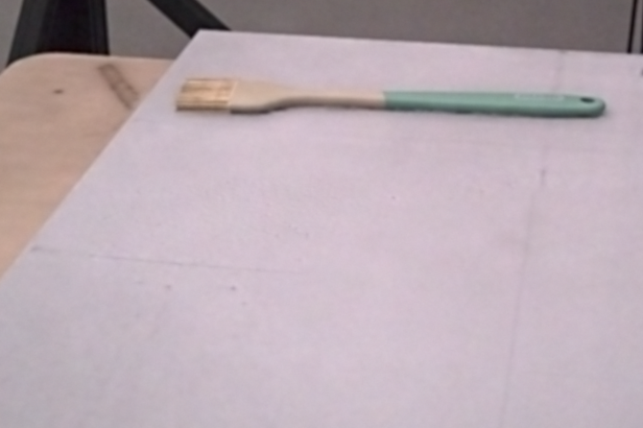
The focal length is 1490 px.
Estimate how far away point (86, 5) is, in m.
2.13
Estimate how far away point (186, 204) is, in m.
0.62
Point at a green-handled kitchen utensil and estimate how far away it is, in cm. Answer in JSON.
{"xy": [197, 100], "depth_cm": 70.9}
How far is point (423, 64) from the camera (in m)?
0.76
